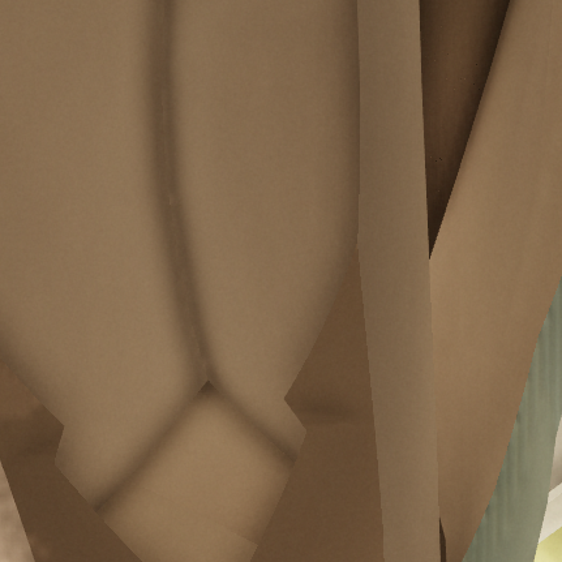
Q1. What's the distance to the point at 464,278 from the camera position? No need to be exact.
A1. 4 cm

Q2. Between the point at 14,407 and the point at 407,473, what's the distance? No need to be exact.
A2. 1 cm

Q3. Estimate how far from the lens the point at 261,210 is. No need to be exact.
A3. 3 cm

